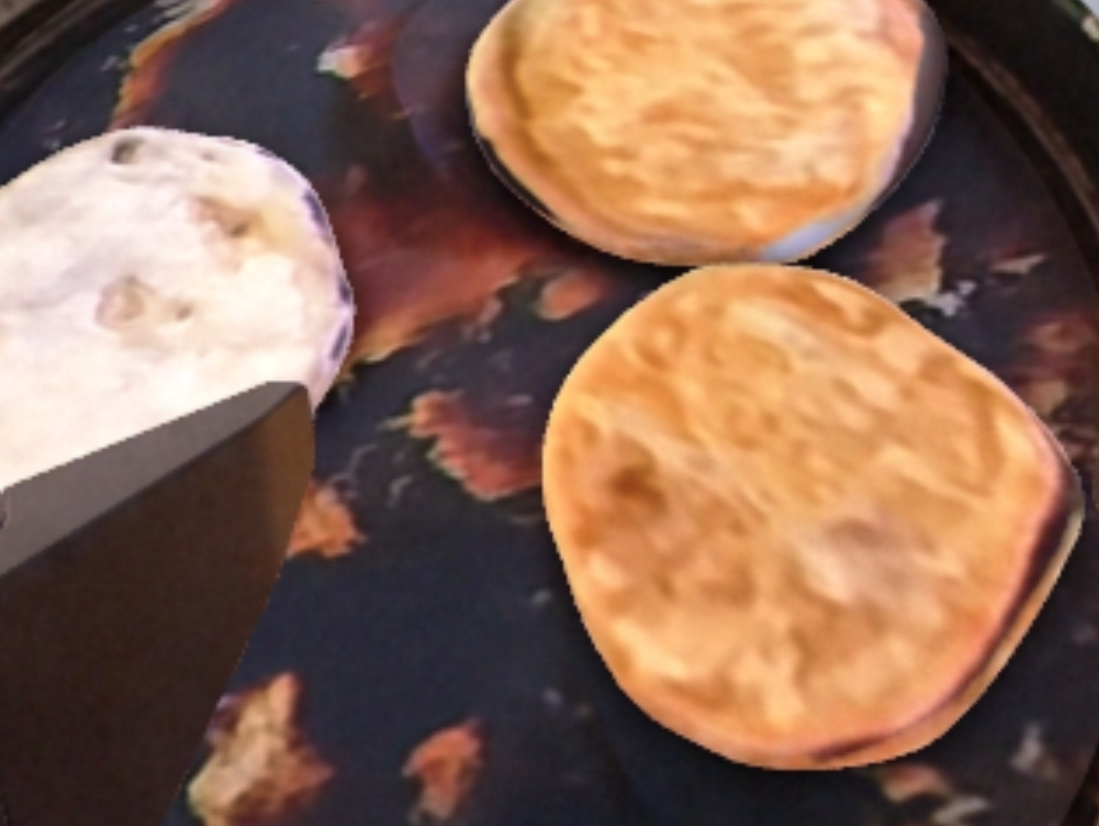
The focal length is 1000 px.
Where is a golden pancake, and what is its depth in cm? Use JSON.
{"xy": [848, 530], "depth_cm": 34.9}
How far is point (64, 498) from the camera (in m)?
0.074
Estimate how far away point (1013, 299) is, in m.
0.401
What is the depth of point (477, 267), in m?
0.409
